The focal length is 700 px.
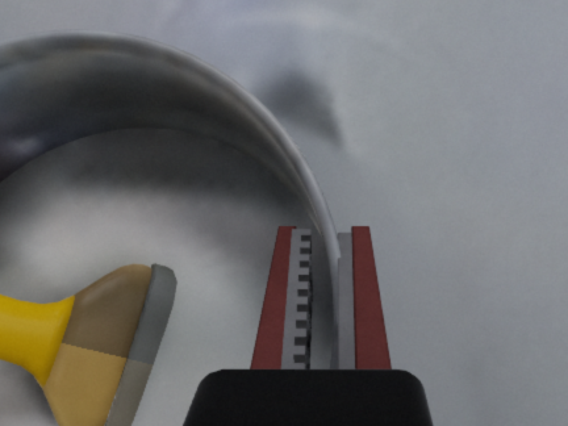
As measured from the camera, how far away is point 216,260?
0.651ft

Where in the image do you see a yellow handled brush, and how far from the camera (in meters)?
[103, 324], 0.190 meters

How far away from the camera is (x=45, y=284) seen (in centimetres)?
20.7

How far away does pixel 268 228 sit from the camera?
0.20 meters

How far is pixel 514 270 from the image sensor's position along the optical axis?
24.0cm

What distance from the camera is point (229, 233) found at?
7.87 inches

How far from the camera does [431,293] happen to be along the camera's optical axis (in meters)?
0.24

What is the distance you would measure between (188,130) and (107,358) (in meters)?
0.07

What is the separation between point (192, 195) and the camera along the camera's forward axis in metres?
0.20

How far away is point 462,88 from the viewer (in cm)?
26.1

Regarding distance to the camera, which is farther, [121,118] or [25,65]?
[121,118]

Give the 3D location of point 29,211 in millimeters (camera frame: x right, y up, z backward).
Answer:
(-76, 1, -215)

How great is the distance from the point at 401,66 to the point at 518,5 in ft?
0.17

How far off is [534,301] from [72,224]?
0.15 m

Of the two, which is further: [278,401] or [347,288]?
[347,288]

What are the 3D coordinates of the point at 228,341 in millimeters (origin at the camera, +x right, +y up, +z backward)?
(-15, -35, -192)

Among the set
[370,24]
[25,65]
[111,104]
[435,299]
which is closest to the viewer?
[25,65]

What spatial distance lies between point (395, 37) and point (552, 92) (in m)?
0.07
